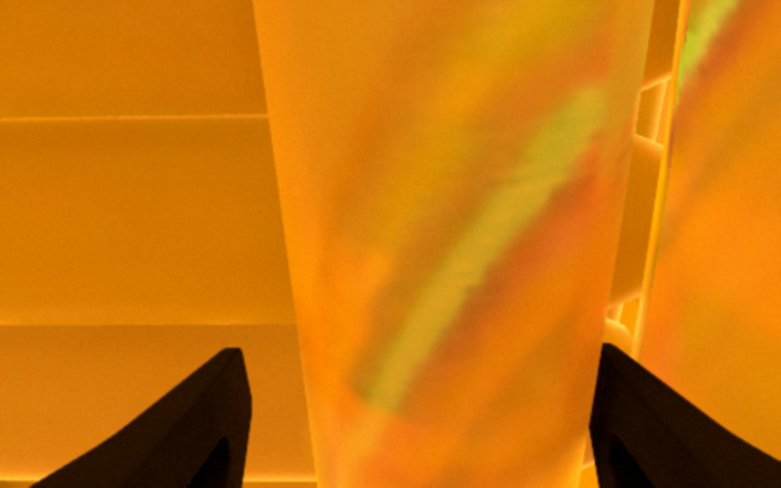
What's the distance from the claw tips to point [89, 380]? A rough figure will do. 10 centimeters
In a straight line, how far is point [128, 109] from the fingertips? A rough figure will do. 8 centimeters
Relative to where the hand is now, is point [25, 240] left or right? left
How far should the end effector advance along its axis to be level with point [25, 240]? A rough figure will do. 3 centimeters
